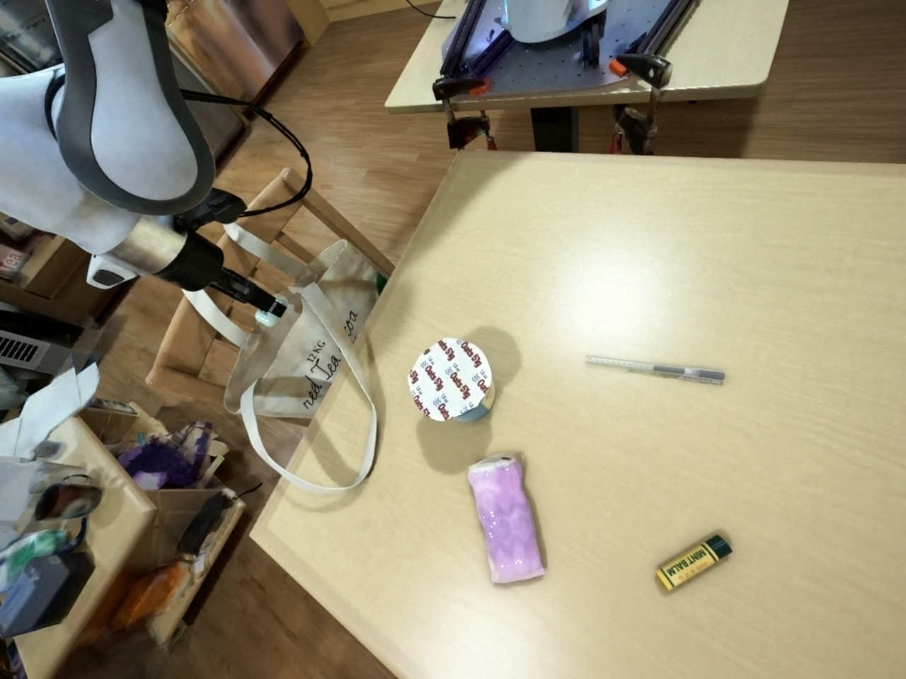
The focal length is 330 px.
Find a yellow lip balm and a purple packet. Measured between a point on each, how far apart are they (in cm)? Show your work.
Yellow lip balm: at (688, 559), depth ≈ 30.8 cm
Purple packet: at (509, 520), depth ≈ 36.3 cm
Difference in the image plane ≈ 15.6 cm
Depth difference = 36.3 - 30.8 = 5.5 cm
Distance = sqrt(difference in the image plane^2 + depth difference^2) = sqrt(15.6^2 + 5.5^2) = 16.5 cm
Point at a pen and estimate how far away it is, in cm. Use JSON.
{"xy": [698, 372], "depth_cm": 36.6}
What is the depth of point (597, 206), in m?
0.503
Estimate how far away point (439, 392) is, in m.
0.382
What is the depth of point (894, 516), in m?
0.287
